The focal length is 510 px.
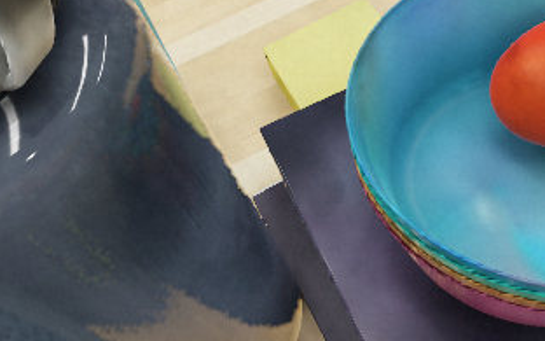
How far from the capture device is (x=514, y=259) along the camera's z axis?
16.2 centimetres

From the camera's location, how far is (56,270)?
109 millimetres

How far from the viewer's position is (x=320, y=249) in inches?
8.01

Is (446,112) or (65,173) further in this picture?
(446,112)

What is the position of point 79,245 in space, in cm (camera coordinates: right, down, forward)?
(-4.0, 1.6, 10.8)

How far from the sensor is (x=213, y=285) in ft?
0.51

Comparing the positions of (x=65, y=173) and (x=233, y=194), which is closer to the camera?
(x=65, y=173)

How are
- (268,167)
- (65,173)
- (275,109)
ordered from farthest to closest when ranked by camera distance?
(275,109) → (268,167) → (65,173)

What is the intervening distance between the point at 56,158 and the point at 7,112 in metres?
0.01

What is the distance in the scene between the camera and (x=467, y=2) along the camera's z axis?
18.4 centimetres

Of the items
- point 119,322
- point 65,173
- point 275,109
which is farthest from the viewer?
point 275,109

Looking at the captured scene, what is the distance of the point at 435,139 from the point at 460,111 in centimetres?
1.7

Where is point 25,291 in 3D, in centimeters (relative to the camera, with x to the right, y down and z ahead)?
(-5.2, 2.5, 10.9)

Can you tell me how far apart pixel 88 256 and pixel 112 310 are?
0.02 meters

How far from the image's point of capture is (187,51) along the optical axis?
0.38 m

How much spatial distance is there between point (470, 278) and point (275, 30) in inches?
10.98

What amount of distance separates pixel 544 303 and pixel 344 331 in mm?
115

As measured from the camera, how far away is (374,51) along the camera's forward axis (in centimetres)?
17.2

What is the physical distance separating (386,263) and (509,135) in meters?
0.07

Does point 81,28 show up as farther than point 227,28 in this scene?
No

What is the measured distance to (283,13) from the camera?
0.38 m

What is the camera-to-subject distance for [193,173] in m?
0.13

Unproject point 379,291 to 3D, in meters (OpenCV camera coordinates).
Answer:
(0.040, 0.045, 0.187)
